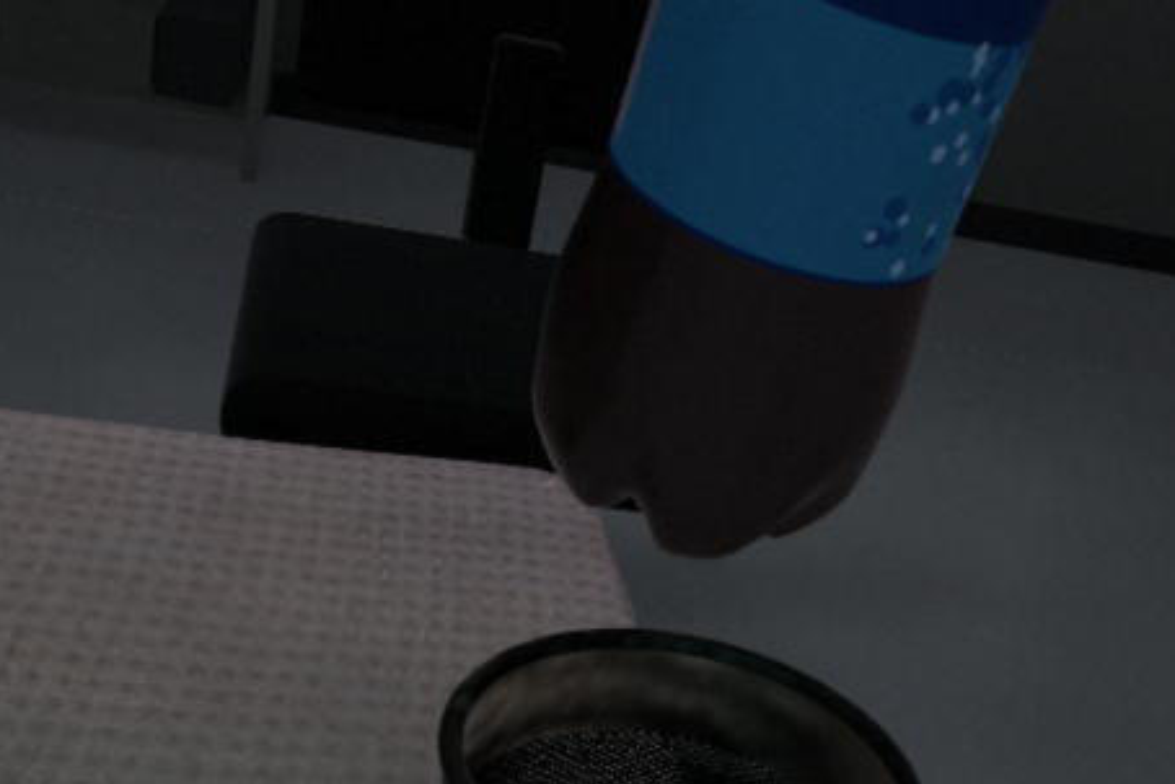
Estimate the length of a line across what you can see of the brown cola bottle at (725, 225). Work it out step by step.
Physical size ≈ 5.1 cm
Edge pixels: (595, 176), (926, 302)
Size in the image = √((926 − 595)² + (302 − 176)²) = 354 px
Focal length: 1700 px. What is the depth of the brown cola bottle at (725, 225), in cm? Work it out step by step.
Depth = focal length × physical size ÷ size in the image = 1700 × 5.1 ÷ 354 = 24.5 cm
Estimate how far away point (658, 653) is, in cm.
34.3
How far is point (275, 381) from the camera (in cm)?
121.6
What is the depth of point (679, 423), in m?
0.240
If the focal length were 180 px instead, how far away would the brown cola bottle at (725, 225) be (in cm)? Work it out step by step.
Depth = focal length × physical size ÷ size in the image = 180 × 5.1 ÷ 354 = 2.6 cm
